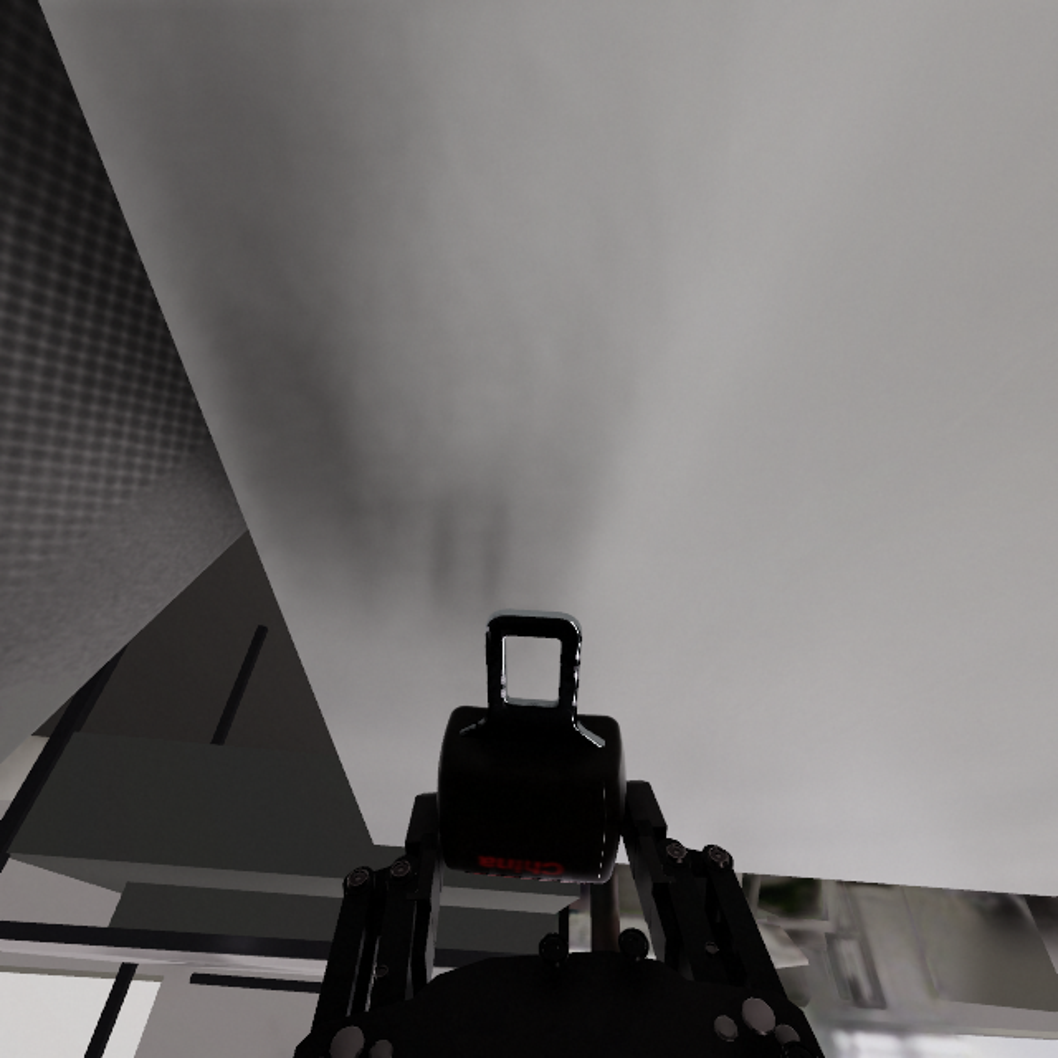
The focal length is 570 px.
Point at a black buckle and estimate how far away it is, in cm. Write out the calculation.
Location: (529, 756)
Endpoints: (443, 738), (624, 751)
Size in the image = sqrt((624 - 443)^2 + (751 - 738)^2) = 181 px
Physical size: about 4.7 cm
Distance = focal length * physical size / size in the image = 570 * 4.7 / 181 = 14.8 cm
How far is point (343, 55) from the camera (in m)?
0.09
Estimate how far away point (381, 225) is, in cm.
10.8
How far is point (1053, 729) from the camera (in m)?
0.27
